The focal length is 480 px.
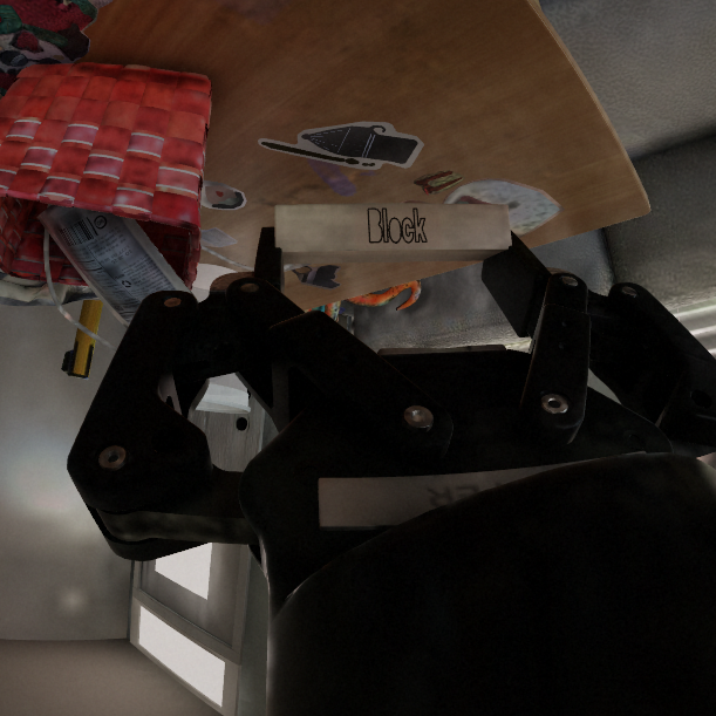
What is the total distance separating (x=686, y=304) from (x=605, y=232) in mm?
288

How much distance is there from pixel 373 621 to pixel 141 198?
0.631 ft

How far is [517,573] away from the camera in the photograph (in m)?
0.038

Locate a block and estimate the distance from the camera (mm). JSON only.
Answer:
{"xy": [333, 238], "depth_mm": 139}

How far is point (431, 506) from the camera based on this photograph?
2.73 inches

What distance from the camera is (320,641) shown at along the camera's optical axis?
0.044m

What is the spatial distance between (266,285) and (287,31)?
144mm

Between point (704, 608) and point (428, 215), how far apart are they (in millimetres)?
130

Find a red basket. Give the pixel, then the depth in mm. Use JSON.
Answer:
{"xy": [28, 161], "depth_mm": 166}

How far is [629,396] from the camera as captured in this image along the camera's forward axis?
0.396 ft

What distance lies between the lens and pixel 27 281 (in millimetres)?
416

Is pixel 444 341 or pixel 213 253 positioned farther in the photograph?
pixel 444 341

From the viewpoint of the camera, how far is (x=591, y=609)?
3.3cm

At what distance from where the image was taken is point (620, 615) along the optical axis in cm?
3.2

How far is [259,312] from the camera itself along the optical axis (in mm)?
105

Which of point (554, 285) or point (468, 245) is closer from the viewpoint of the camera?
point (554, 285)

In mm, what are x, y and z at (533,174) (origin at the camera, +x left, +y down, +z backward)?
(-118, -115, -287)

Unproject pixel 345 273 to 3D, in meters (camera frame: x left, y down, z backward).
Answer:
(0.012, -0.083, -0.470)

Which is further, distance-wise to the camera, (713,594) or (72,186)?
(72,186)
